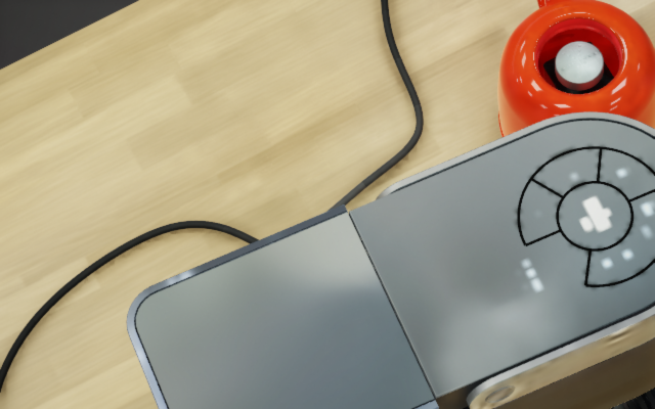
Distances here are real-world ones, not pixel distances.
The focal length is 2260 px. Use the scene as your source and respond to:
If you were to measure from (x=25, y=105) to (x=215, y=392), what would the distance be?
19.02 inches

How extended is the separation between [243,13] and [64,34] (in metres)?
0.895

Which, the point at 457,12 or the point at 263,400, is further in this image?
the point at 457,12

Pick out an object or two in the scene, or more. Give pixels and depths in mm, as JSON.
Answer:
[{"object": "black power cord", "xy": [138, 239], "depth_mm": 1480}]

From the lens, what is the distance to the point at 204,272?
1.135 m

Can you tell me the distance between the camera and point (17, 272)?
148.6 cm

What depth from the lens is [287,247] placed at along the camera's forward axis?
1.136m

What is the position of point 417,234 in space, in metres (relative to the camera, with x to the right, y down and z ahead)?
(0.045, 0.015, 1.131)

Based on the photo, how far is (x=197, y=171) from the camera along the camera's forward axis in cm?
150.3

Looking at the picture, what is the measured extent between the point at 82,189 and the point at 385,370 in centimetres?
45.6

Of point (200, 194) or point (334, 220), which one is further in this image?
point (200, 194)

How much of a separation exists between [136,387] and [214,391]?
343 millimetres

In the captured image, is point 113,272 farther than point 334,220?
Yes

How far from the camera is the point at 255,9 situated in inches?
61.04

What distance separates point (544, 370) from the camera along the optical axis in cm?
110.6

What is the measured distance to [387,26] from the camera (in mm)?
1521

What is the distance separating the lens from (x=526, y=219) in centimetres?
112.8

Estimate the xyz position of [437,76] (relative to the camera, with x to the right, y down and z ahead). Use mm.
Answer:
(74, -86, 1514)
